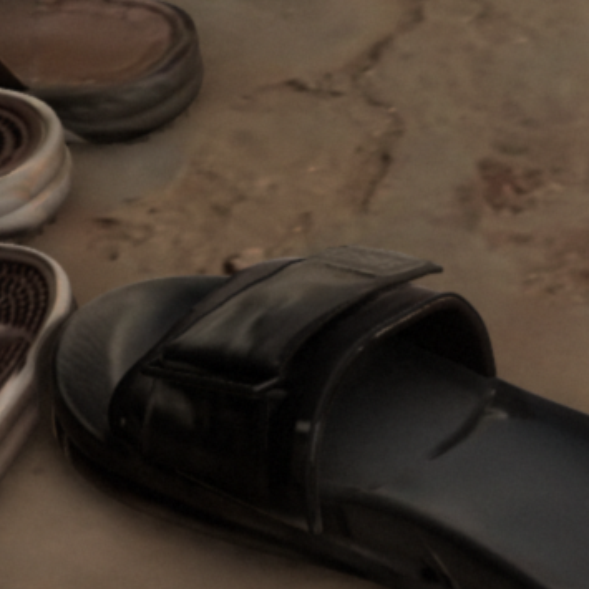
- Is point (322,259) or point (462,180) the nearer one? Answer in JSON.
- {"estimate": "point (322,259)"}
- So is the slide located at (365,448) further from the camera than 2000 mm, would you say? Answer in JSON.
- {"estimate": false}
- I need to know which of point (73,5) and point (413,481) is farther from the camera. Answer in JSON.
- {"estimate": "point (73,5)"}
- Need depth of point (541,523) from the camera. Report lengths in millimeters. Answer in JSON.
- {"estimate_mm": 814}
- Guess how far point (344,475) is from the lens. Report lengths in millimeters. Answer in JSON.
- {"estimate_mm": 833}
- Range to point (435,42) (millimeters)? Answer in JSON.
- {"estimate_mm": 1111}
